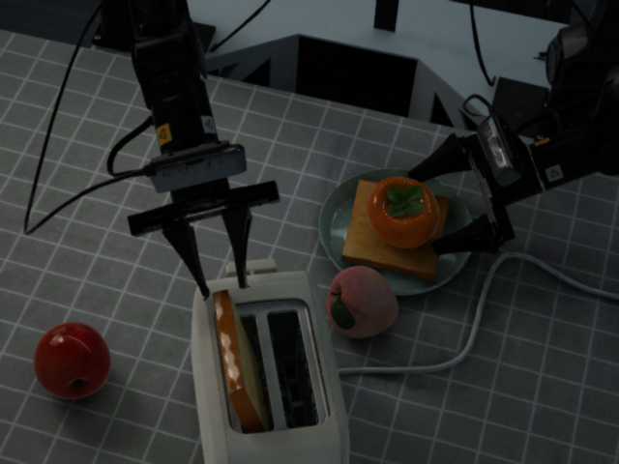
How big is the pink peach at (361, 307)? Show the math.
Physical size: about 7.8 cm
Edge pixels: (344, 270), (375, 334)
Size in pixels = sqrt((375 - 344)^2 + (334 - 270)^2) = 71 px
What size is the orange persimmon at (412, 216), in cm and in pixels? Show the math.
Physical size: about 8.6 cm
Edge pixels: (369, 195), (436, 229)
Size in pixels = sqrt((436 - 369)^2 + (229 - 195)^2) = 75 px
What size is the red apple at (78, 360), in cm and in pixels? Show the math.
Physical size: about 8.1 cm
Edge pixels: (32, 360), (111, 360)
Size in pixels = 111 - 32 = 79 px
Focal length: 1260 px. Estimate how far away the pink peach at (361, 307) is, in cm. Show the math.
Depth = focal length * physical size / size in pixels = 1260 * 7.8 / 71 = 138.4 cm
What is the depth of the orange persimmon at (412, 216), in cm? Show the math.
Depth = focal length * physical size / size in pixels = 1260 * 8.6 / 75 = 144.5 cm
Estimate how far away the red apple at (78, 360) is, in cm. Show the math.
Depth = focal length * physical size / size in pixels = 1260 * 8.1 / 79 = 129.2 cm
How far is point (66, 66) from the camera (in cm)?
165.1
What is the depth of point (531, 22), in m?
1.76
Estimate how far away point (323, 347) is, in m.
1.22
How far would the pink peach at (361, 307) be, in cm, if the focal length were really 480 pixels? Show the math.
Depth = focal length * physical size / size in pixels = 480 * 7.8 / 71 = 52.7 cm
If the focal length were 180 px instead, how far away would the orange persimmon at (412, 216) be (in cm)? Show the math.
Depth = focal length * physical size / size in pixels = 180 * 8.6 / 75 = 20.6 cm
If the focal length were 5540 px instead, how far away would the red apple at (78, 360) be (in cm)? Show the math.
Depth = focal length * physical size / size in pixels = 5540 * 8.1 / 79 = 568.0 cm
